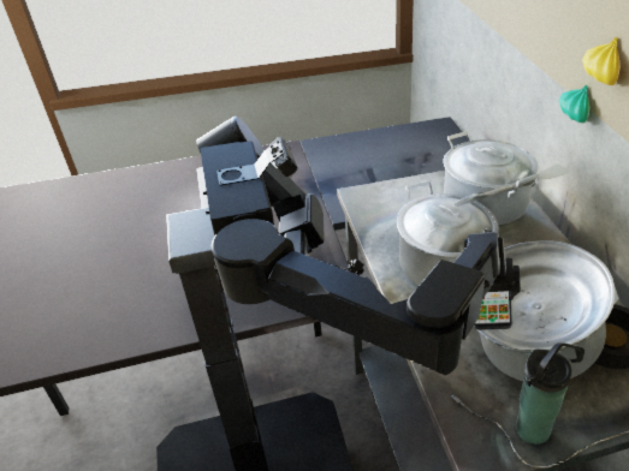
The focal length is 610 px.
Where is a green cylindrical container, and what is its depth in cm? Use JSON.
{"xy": [532, 398], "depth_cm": 120.2}
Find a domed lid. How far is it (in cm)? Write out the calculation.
Location: (514, 164)
Opposite edges: (444, 165), (537, 165)
Apparent span = 537 - 444 = 93 px
Physical span ≈ 27.1 cm
Depth = focal length × physical span / apparent span = 610 × 27.1 / 93 = 177.8 cm
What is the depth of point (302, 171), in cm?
242.6
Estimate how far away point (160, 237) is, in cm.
211.3
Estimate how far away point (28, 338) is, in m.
1.763
